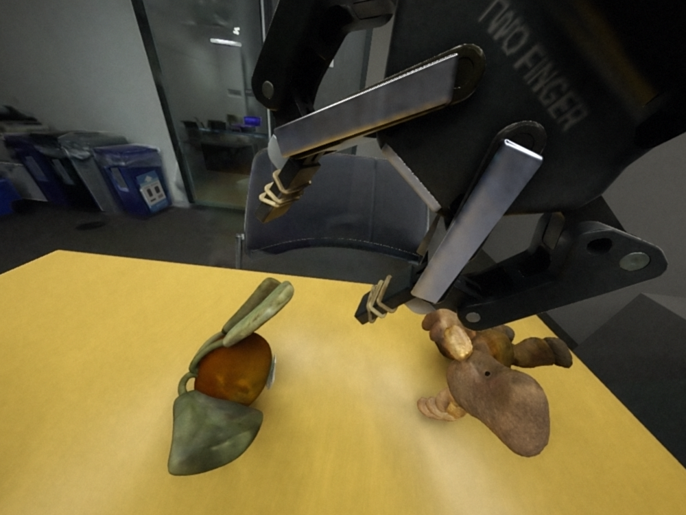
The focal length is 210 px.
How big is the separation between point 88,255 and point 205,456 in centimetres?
49.6

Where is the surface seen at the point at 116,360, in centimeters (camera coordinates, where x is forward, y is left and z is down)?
(24.7, 26.9, 12.2)

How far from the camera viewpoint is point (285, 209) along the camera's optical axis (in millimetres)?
120

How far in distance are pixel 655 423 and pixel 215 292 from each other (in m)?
0.743

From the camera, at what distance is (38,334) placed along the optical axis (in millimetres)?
262

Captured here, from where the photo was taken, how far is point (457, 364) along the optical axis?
0.189m

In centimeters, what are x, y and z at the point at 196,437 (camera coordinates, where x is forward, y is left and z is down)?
(14.8, 10.3, 12.7)

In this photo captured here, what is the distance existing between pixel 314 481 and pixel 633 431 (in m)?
0.365

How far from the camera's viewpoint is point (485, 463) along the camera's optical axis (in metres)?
0.209

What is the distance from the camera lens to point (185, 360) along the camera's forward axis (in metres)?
0.257

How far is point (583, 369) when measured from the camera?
314 mm

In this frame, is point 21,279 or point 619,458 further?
point 21,279

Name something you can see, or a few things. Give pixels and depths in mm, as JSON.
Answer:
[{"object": "brown plush toy", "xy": [513, 421], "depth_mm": 143}]

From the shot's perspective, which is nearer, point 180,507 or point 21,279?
point 180,507

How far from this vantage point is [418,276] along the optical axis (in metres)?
0.101

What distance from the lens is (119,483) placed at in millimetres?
169

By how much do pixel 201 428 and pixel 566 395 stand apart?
41.3cm
